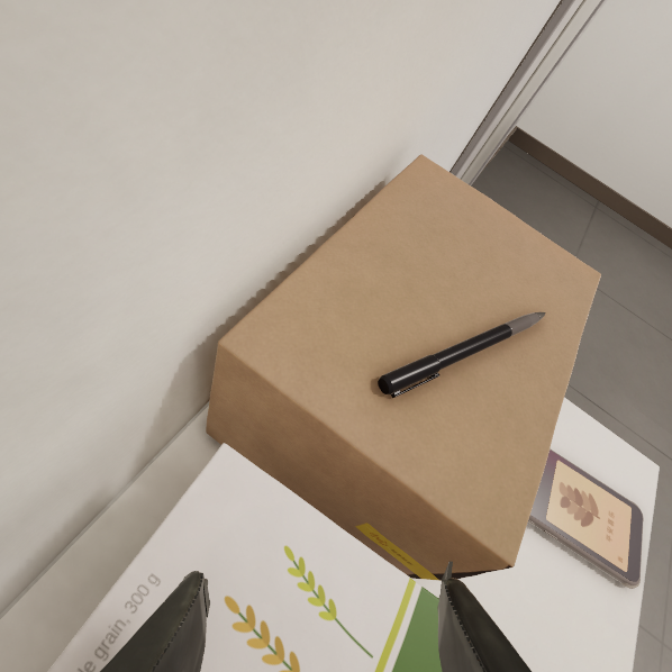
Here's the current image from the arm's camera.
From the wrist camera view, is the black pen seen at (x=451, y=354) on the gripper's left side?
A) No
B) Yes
A) No
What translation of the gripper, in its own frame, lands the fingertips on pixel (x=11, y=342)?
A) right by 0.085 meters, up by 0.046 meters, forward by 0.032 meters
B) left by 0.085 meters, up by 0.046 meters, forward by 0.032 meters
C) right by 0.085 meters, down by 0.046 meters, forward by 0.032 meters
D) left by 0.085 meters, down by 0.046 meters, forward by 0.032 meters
B) left by 0.085 meters, up by 0.046 meters, forward by 0.032 meters
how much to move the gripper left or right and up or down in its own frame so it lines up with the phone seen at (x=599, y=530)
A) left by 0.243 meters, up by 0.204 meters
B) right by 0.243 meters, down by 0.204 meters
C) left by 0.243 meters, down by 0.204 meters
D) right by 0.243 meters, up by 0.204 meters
B) right by 0.243 meters, down by 0.204 meters
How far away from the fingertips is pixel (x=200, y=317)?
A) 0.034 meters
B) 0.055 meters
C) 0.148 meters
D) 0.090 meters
C) 0.148 meters
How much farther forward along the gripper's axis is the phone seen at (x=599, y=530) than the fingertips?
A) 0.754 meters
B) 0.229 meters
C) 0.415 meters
B) 0.229 meters
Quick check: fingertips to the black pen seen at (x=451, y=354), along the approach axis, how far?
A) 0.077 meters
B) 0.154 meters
B) 0.154 meters
